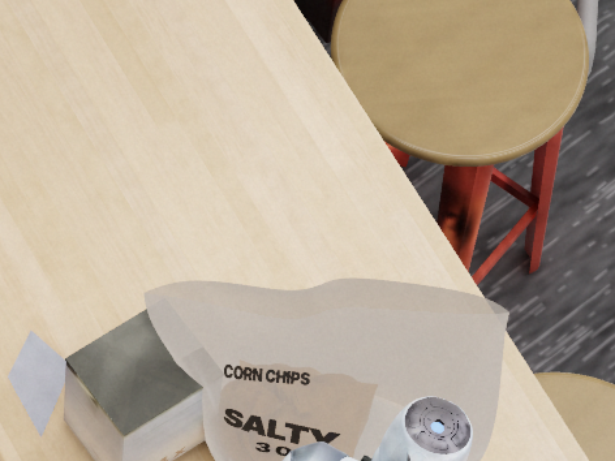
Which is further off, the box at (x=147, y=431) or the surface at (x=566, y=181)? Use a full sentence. For the box at (x=147, y=431) versus the surface at (x=566, y=181), the deeper object is the surface at (x=566, y=181).
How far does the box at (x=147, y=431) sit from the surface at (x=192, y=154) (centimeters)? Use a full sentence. The 3D distance between the surface at (x=192, y=154) and the box at (x=147, y=431) comes to 45 centimeters.
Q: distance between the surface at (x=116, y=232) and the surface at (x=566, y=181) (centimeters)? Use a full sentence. From the surface at (x=116, y=232) to the surface at (x=566, y=181) it is 135 centimeters.
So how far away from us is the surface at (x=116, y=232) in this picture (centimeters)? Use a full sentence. The surface at (x=116, y=232) sits 459 centimeters from the camera.
